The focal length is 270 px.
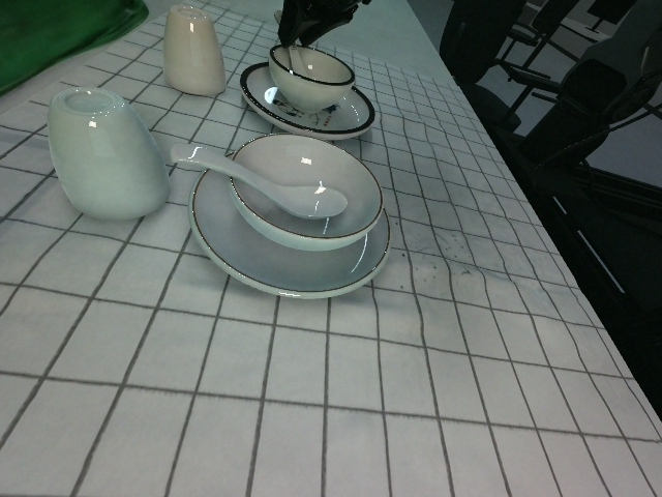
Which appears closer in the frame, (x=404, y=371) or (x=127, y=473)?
(x=127, y=473)

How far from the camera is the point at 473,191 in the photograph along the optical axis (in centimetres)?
38.5

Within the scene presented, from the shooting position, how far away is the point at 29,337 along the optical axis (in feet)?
0.473

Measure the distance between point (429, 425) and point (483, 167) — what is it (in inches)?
15.35

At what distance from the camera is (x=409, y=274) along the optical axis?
10.07 inches

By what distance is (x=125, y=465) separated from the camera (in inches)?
5.02

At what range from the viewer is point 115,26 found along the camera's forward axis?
14.54 inches

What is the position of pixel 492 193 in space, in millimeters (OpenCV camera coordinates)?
(225, -78, 396)

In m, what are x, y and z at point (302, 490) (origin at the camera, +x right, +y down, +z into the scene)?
(-0.015, 0.128, 0.144)

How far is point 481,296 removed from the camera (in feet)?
0.876

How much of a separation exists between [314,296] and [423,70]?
0.701 metres

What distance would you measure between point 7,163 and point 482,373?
0.408 metres

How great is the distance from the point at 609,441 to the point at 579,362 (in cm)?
5.9

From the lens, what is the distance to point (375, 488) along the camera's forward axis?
0.508ft

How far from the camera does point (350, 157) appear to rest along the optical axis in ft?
0.843

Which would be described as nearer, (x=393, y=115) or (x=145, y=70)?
(x=145, y=70)

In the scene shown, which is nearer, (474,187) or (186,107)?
(186,107)

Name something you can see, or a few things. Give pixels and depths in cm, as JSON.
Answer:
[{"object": "plain pale cup", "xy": [95, 144], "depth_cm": 16.3}, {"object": "plain spoon", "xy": [323, 208], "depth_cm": 24.9}, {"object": "white bowl", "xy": [310, 91], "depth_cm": 32.1}]
